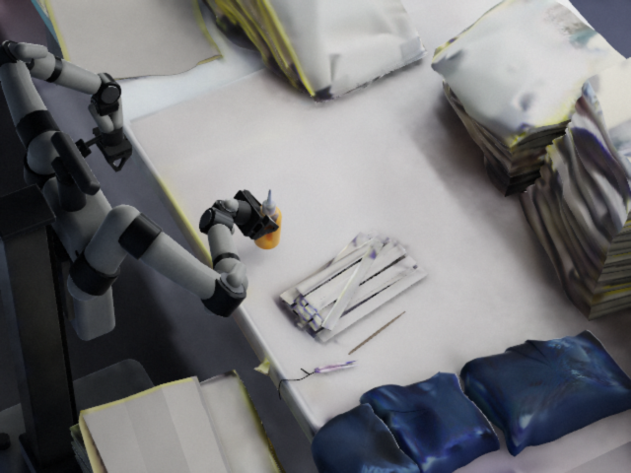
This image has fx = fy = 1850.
Relative to the camera, point <468, 56> sits at a depth of 471 centimetres.
Measured from the camera, point <351, 243> is 458 centimetres away.
Relative to the camera, point <422, 164> sits at a depth of 477 centimetres.
Point <252, 311> has a depth from the camera of 446 centimetres.
